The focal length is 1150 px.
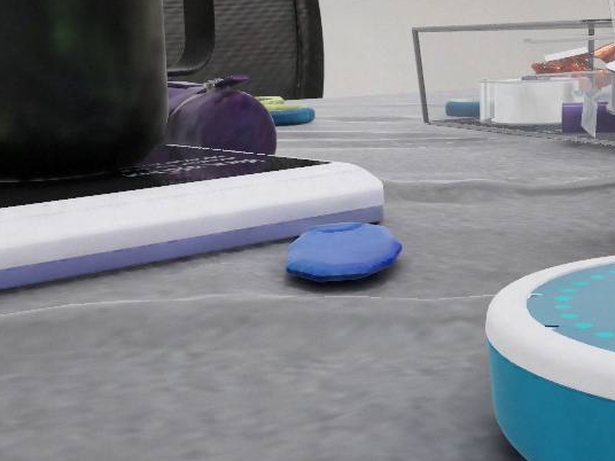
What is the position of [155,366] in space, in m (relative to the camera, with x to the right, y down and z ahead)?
(-0.027, 0.025, 0.209)

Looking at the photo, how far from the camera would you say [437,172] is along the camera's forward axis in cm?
45.4

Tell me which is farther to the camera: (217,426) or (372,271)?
(372,271)

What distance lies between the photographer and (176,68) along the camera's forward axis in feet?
1.295

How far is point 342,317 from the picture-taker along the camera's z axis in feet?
0.731

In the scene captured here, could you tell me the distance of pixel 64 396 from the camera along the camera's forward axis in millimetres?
193

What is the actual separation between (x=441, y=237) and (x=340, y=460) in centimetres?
16.4

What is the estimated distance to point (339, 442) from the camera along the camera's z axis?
6.39 inches

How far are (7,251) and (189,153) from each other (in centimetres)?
13.4

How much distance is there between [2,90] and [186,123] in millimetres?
126

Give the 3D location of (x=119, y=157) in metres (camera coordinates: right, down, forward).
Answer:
(-0.055, -0.021, 0.338)

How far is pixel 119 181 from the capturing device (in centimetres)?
32.7

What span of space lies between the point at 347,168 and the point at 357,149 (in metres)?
0.195

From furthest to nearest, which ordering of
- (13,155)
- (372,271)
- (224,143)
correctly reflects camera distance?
(224,143)
(13,155)
(372,271)

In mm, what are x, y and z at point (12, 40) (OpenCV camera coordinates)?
(-80, -52, 314)

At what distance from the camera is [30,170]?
12.87 inches

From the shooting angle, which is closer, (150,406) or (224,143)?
(150,406)

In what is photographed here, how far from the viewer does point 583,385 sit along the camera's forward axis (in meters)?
0.132

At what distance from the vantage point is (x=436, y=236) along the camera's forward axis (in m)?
0.316

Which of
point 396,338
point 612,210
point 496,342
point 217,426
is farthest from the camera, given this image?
point 612,210

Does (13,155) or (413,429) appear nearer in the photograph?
(413,429)

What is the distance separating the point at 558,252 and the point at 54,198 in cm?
13.0

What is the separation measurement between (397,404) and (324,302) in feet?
0.187
